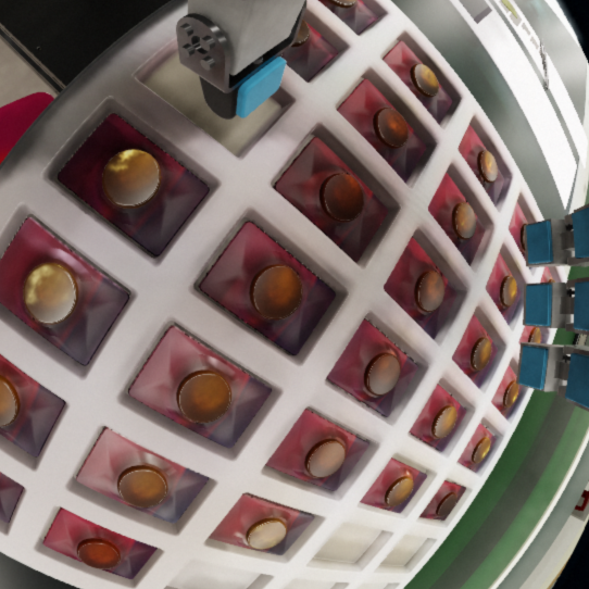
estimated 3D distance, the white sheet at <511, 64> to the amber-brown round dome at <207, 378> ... 0.44m.
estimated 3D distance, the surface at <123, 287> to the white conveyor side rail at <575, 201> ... 0.54m.
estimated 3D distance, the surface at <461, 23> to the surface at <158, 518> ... 0.46m.
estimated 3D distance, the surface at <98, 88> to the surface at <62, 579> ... 0.22m.
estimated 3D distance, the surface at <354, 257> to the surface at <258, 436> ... 0.09m.
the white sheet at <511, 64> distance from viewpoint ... 0.27m.
